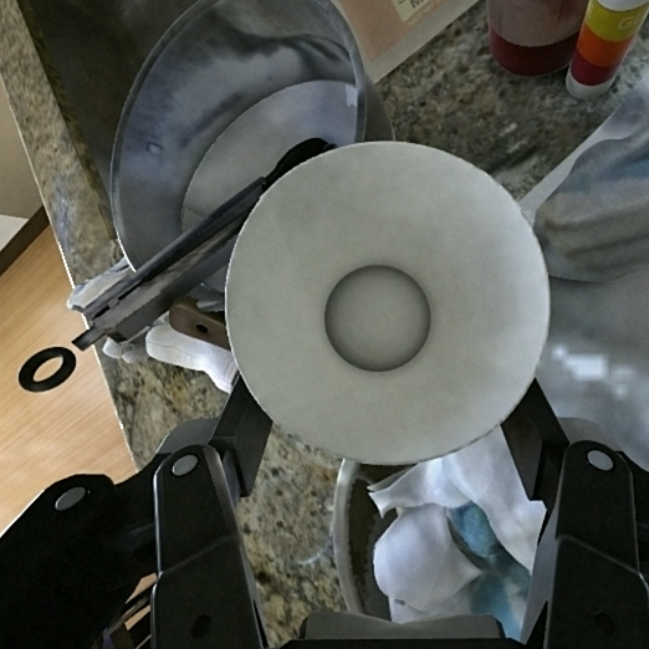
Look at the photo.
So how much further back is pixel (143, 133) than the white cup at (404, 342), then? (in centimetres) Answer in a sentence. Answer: How much farther pixel (143, 133) is than the white cup at (404, 342) from the camera: 6.1 cm.
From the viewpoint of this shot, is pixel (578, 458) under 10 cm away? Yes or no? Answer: yes
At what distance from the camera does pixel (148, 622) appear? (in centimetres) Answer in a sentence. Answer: The z-distance from the camera to pixel (148, 622) is 153.3 cm.
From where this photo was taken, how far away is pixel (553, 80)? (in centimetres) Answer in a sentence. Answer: From where the picture was taken, pixel (553, 80) is about 20.4 cm away.
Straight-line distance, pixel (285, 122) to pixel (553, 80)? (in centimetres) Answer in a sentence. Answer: Pixel (285, 122) and pixel (553, 80) are 20.8 cm apart.
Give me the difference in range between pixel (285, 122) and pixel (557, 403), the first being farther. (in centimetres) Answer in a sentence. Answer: Measured from the camera, pixel (285, 122) sits behind pixel (557, 403) by 10.6 cm.
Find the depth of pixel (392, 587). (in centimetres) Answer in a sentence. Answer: Looking through the camera, pixel (392, 587) is about 20.9 cm away.
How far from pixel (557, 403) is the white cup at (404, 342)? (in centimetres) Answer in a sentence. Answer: Measured point to point, the white cup at (404, 342) and pixel (557, 403) are 8.1 cm apart.
